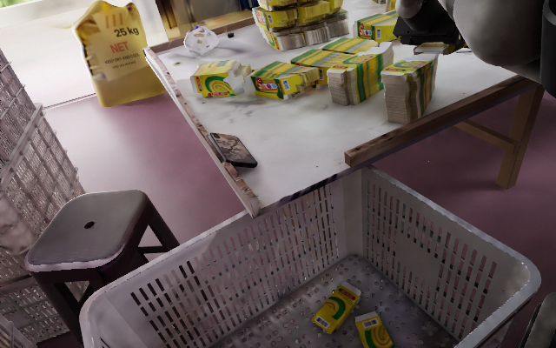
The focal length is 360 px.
Calculate the distance from the plastic crate @ [113, 301] to the yellow box @ [323, 316].
[A] 0.447 m [B] 0.129 m [C] 0.069 m [D] 0.240 m
[A] 0.447 m
Tell me how far into the scene the plastic crate @ [113, 301] sits, measured from the camera.
[A] 0.352 m [B] 0.623 m
[B] 0.623 m
Identify whichever of the yellow box @ [323, 316] and the point at [209, 185] lies farther from the camera.
[A] the point at [209, 185] [B] the yellow box @ [323, 316]
[A] the point at [209, 185]
Compute the depth difference, the point at [315, 54] minus the point at [281, 265].
[A] 0.447 m [B] 0.228 m [C] 0.876 m [D] 0.117 m
[B] 0.228 m
The point at [293, 40]: how much farther than the point at [308, 65]?
[A] 0.300 m [B] 0.172 m
[A] 0.300 m
Estimate, in the real 3D scene, the distance from the point at [293, 40] to the point at [308, 65].
[A] 1.195 m [B] 0.649 m [C] 0.192 m [D] 0.353 m
[D] 0.353 m
I'd like to know the distance between the point at [368, 150] and the point at [470, 155].
[A] 1.771 m [B] 1.212 m [C] 0.568 m [D] 0.830 m
[B] 1.212 m
Using depth, how far is the point at [209, 185] from the point at [281, 265]?
[A] 0.670 m [B] 1.075 m [C] 0.417 m [D] 1.726 m
[B] 1.075 m
